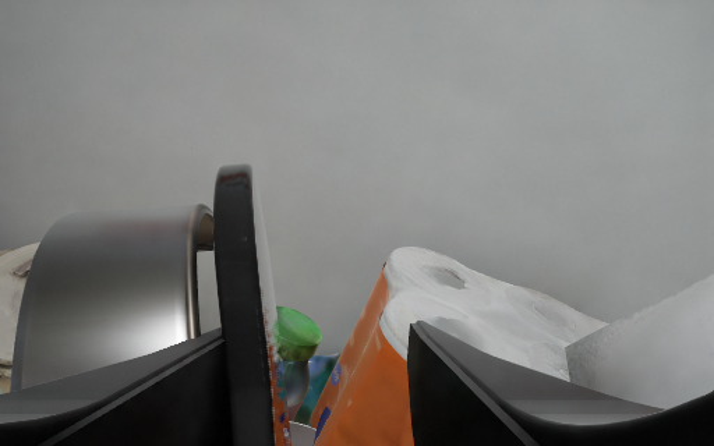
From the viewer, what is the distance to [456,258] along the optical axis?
2.448ft

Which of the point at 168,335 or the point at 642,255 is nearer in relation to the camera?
the point at 168,335

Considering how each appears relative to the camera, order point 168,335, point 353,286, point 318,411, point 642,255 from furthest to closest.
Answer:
point 353,286, point 642,255, point 318,411, point 168,335

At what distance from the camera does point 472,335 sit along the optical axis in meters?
0.477

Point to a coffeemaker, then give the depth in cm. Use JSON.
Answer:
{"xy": [88, 272], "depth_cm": 10.0}

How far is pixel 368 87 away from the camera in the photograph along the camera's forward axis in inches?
28.52

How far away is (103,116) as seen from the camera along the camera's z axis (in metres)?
0.809

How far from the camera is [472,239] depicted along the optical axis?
29.01 inches

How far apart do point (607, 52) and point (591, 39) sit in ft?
0.067

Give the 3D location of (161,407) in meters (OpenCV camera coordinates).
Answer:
(-0.021, 0.019, 0.067)

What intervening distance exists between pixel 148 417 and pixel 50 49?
859 mm

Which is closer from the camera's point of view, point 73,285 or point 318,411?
point 73,285

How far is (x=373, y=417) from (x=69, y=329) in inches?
14.79

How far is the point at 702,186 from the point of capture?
2.194ft

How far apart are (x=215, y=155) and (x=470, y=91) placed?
1.037ft

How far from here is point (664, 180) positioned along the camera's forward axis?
0.676 meters

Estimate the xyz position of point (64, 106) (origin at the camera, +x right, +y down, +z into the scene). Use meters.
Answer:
(-0.373, -0.149, 0.818)

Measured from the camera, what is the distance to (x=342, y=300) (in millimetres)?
791
